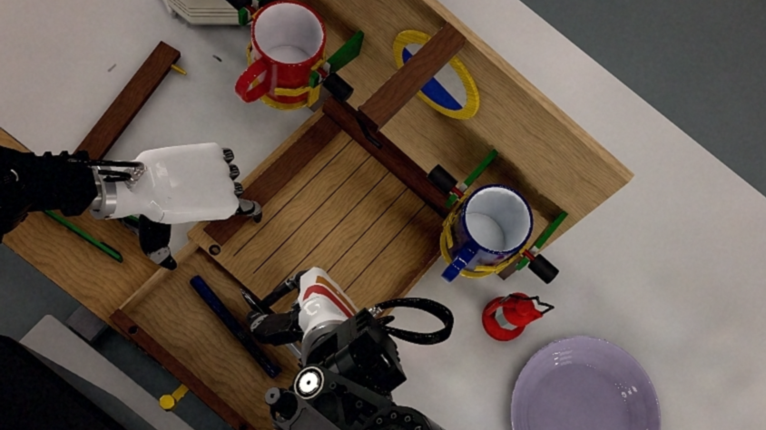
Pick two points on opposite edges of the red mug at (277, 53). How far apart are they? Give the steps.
True span ≈ 6.0 cm
Edges: (252, 46), (314, 63)
Apparent span = √((314 − 252)² + (63 − 46)²) = 64 px
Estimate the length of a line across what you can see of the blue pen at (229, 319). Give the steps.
True span ≈ 15.0 cm
Edges: (192, 277), (277, 375)
Apparent span = √((277 − 192)² + (375 − 277)²) = 130 px
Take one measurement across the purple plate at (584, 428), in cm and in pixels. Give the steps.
True span ≈ 19.3 cm
Edges: (511, 417), (660, 417)
Apparent span = 660 − 511 = 149 px
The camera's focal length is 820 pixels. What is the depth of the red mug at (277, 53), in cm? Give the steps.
Depth = focal length × true span ÷ apparent span = 820 × 6.0 ÷ 64 = 76.9 cm
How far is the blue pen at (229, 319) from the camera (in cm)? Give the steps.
Depth = focal length × true span ÷ apparent span = 820 × 15.0 ÷ 130 = 94.6 cm
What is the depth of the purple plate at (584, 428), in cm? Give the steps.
Depth = focal length × true span ÷ apparent span = 820 × 19.3 ÷ 149 = 106.2 cm
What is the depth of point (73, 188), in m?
0.72
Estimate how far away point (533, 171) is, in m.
0.80
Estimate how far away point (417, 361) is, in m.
1.01
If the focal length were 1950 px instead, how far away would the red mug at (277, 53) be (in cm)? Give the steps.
Depth = focal length × true span ÷ apparent span = 1950 × 6.0 ÷ 64 = 182.8 cm
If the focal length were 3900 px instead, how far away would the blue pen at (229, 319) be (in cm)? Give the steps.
Depth = focal length × true span ÷ apparent span = 3900 × 15.0 ÷ 130 = 450.0 cm
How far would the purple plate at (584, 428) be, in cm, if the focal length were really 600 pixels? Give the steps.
Depth = focal length × true span ÷ apparent span = 600 × 19.3 ÷ 149 = 77.7 cm
